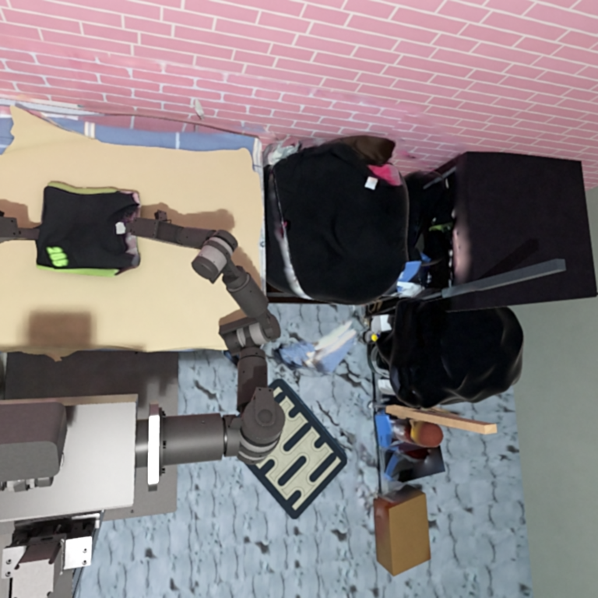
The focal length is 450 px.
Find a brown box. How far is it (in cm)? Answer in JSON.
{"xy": [392, 520], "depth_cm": 196.6}
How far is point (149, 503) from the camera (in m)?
1.536
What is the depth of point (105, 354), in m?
1.557
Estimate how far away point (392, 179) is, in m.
1.528
